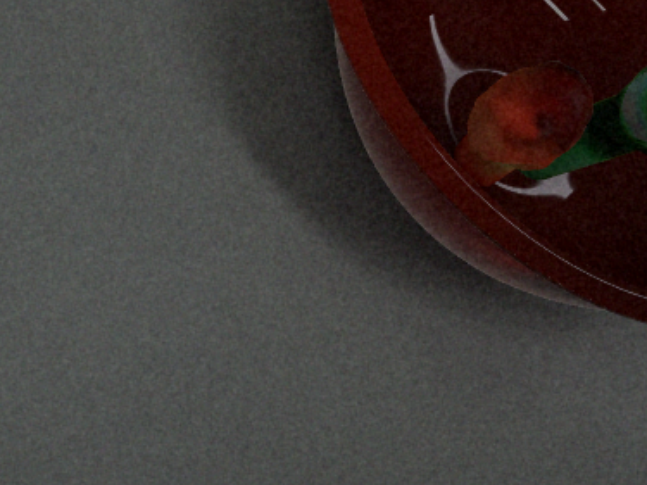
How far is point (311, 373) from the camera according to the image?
0.199m

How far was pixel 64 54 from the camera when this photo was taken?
0.691 ft

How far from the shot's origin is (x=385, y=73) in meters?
0.168

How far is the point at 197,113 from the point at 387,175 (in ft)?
0.179

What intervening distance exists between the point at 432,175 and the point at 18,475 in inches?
3.88

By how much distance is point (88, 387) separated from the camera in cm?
18.0

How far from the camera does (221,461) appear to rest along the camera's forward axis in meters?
0.184

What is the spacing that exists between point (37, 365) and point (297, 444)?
58mm

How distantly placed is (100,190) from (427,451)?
9.9 cm

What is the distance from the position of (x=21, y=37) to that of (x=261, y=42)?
62mm

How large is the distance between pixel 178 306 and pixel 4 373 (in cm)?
3.8

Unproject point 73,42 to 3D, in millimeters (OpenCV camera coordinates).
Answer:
(-62, -50, 213)

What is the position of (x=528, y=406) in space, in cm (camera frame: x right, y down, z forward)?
(5.5, 4.3, 21.7)

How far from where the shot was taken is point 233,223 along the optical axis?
0.683ft

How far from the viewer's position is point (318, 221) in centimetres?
21.7

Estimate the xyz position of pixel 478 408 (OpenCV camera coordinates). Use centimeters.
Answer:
(4.0, 4.2, 21.2)

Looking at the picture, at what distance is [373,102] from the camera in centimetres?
16.5

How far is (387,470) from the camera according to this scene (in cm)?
19.6
